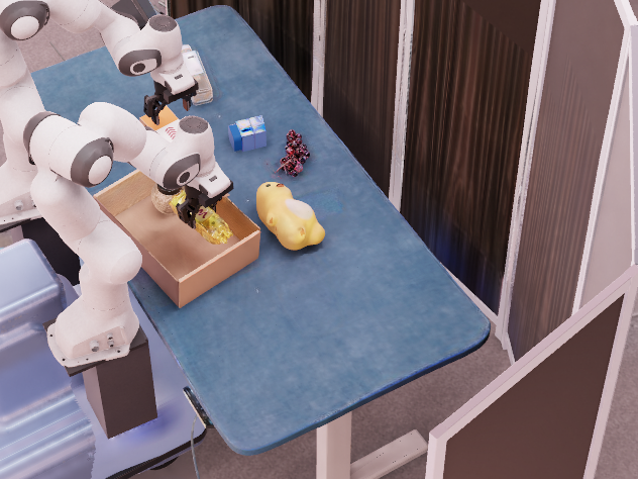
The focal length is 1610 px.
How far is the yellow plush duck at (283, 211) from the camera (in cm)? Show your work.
Actual span ≈ 20.7 cm
Endpoints: (260, 184), (312, 244)
Apparent span = √((312 - 260)² + (244 - 184)²) = 79 px
Depth = focal length × actual span / apparent span = 1610 × 20.7 / 79 = 421.9 cm
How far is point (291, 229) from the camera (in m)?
4.002
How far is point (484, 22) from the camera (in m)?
4.081
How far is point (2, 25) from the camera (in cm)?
370.3
